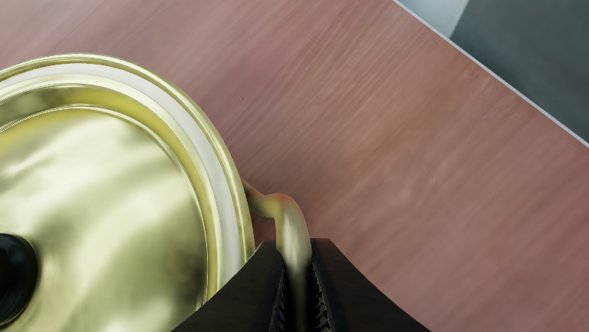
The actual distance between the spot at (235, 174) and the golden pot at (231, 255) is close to twenty-four millimetres.
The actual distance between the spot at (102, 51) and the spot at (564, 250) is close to three hundred twenty-six millimetres.
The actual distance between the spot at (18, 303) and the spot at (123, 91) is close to seventy-four millimetres.
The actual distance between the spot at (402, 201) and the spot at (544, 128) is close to eighty-five millimetres.
